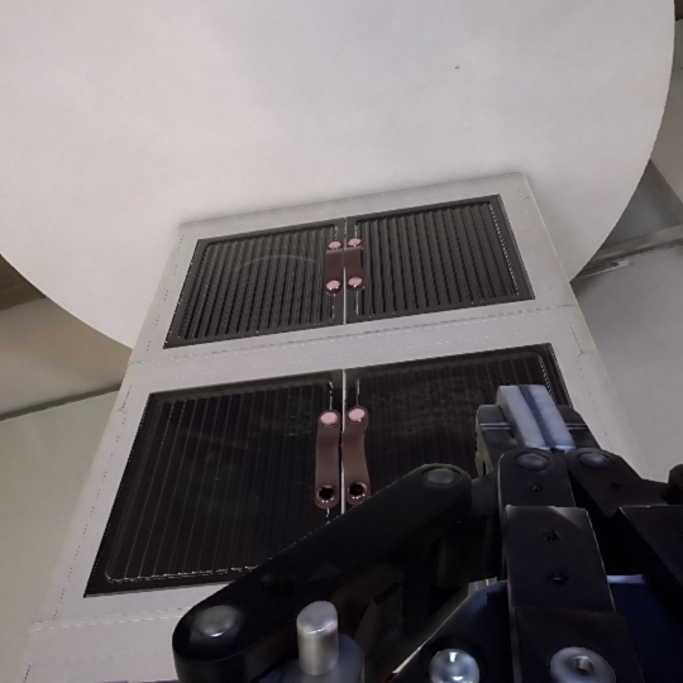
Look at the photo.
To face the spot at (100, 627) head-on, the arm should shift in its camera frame down.
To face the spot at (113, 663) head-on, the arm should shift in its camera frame down.
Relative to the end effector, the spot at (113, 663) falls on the left.
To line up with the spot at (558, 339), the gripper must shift right.
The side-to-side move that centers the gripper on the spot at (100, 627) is 9.2in to the left.
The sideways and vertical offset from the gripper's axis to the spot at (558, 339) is 5.1in to the right and 4.2in down.
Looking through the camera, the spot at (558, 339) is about 23.1in away.
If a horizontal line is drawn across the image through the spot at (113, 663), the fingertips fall above it.
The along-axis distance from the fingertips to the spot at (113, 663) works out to 7.5in.
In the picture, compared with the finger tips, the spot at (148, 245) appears higher.
